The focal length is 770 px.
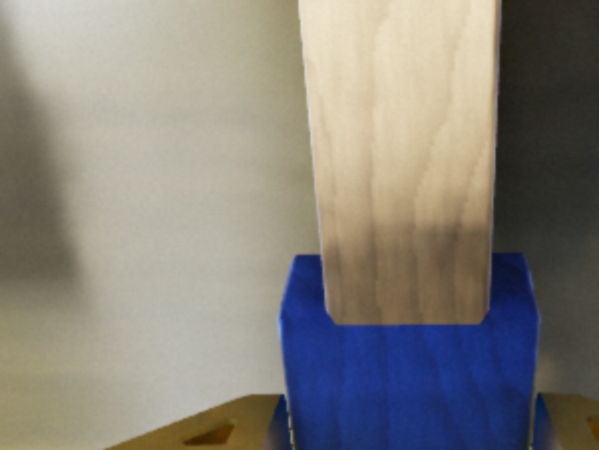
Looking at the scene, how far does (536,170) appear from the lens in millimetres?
112

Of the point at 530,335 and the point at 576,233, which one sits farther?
the point at 576,233

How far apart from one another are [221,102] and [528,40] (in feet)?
0.144

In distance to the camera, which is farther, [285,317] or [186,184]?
[186,184]

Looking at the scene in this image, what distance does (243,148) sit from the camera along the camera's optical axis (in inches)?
4.51

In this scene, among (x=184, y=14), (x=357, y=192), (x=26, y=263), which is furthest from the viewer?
(x=26, y=263)

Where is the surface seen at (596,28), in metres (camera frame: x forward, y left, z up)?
(0.098, -0.040, 0.026)

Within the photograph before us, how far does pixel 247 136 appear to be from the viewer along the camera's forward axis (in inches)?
4.47

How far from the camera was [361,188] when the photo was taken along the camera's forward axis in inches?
2.65

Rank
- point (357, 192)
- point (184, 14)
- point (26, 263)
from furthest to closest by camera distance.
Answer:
point (26, 263) → point (184, 14) → point (357, 192)

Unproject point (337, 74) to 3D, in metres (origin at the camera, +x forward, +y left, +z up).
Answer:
(0.062, -0.003, 0.012)

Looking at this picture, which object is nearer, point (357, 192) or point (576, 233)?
point (357, 192)

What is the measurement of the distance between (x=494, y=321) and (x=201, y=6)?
0.190 feet

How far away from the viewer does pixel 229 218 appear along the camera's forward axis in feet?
0.401

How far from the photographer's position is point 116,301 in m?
0.135

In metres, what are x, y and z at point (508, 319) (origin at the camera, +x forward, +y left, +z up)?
(0.073, -0.020, -0.009)

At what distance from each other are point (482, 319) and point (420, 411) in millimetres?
13

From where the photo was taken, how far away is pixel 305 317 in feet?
0.250

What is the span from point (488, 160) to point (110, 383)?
10.3cm

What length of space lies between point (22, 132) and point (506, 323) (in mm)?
78

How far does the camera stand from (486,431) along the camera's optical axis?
8.1 centimetres

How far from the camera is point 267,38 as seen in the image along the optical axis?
104mm
